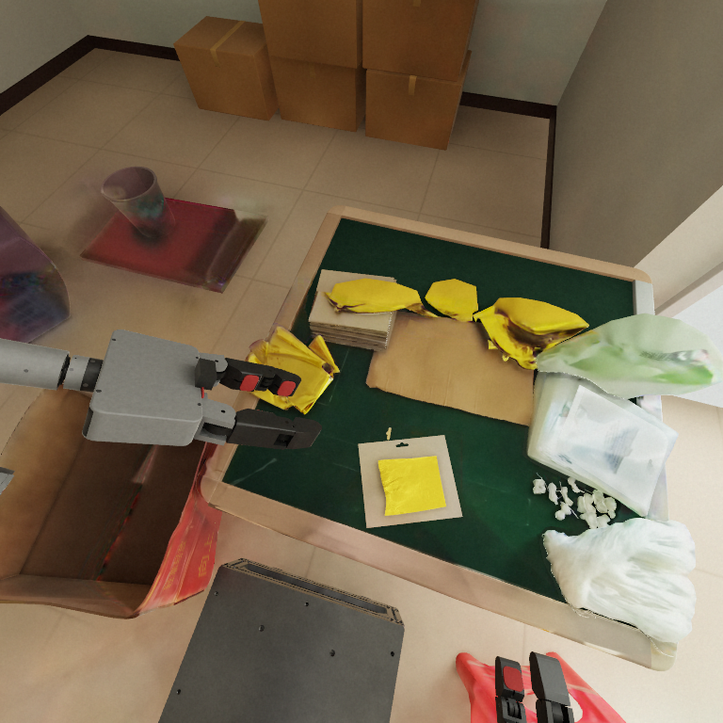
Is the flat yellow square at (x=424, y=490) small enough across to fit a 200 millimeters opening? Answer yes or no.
yes
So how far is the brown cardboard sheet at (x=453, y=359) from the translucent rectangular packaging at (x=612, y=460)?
about 379 millimeters
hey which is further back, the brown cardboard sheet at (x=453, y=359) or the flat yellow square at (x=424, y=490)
the brown cardboard sheet
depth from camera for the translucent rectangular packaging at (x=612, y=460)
about 652 millimeters
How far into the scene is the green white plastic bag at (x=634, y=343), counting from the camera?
about 688 millimeters
